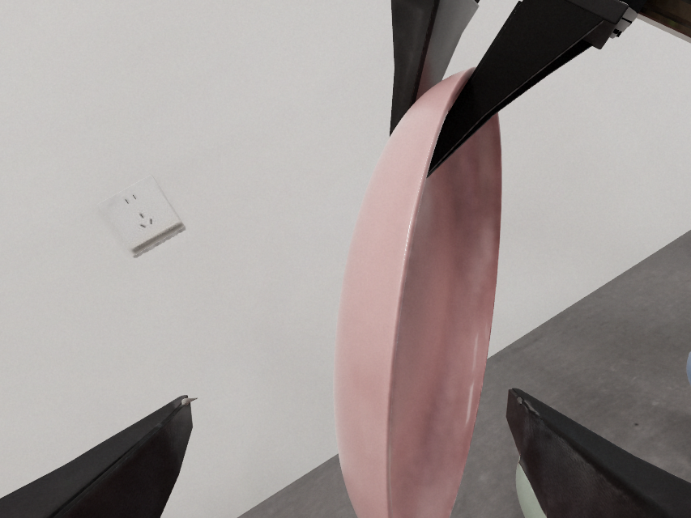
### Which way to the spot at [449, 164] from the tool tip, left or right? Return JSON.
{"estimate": "right"}

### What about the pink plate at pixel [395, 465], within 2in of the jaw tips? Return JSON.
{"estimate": false}

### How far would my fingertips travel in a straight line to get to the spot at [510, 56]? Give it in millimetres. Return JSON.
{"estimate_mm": 116}

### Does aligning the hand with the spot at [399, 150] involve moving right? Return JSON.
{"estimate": true}

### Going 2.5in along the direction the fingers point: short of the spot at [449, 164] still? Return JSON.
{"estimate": true}

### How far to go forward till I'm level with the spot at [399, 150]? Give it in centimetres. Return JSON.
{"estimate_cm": 1.3}

